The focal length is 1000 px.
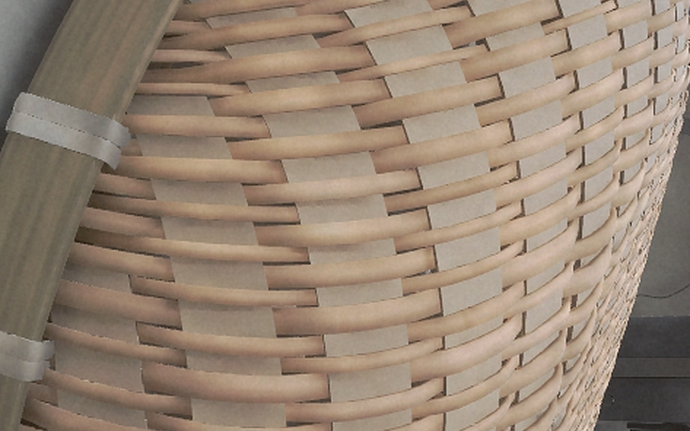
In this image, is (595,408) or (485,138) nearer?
(485,138)

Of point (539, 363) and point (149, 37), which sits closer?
point (149, 37)

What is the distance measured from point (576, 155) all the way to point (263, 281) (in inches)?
2.59

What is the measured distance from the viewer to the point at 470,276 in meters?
0.155

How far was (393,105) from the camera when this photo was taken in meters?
0.149

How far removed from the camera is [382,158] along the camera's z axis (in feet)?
0.489

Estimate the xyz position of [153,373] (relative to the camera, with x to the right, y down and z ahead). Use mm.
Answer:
(-27, 23, 143)

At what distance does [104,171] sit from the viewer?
14.7cm

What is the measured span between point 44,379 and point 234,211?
37 millimetres

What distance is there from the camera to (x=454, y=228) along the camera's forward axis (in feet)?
0.501

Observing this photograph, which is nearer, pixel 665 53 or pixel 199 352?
pixel 199 352

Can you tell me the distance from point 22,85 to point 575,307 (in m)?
0.106

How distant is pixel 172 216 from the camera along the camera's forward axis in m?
0.143

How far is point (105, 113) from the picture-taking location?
14.4 cm

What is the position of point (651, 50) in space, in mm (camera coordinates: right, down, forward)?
(62, -33, 203)

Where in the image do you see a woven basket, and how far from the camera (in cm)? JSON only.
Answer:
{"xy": [15, 304], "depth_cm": 14.3}

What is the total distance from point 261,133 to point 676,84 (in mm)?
124

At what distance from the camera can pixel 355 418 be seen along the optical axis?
0.147 m
